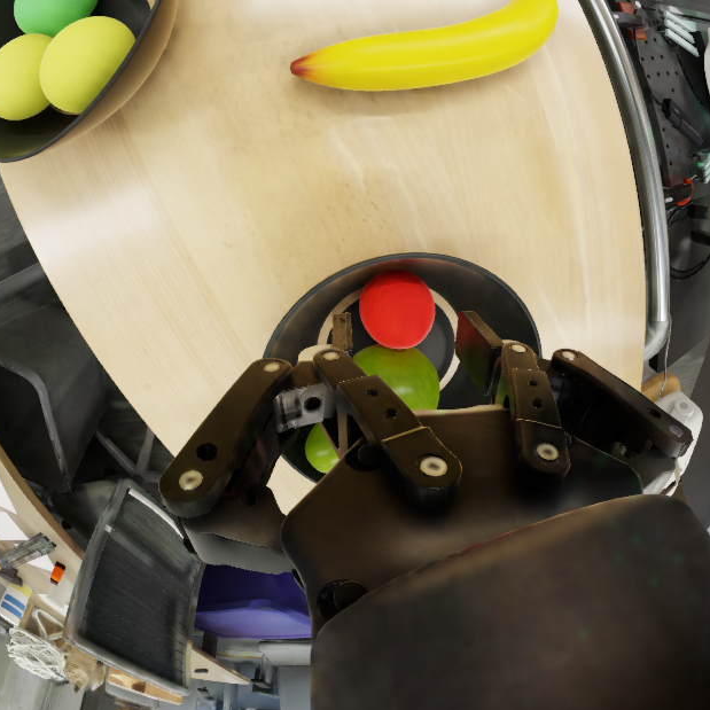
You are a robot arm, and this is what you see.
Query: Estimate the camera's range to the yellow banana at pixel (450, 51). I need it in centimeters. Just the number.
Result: 13.5
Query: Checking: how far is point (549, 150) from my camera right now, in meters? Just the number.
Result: 0.191
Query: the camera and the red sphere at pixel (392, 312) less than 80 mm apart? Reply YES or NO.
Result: NO
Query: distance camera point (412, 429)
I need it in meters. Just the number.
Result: 0.077
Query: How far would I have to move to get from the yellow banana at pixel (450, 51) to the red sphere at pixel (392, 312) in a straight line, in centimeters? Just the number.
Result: 14.9
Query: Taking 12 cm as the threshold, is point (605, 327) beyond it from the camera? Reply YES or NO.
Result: YES
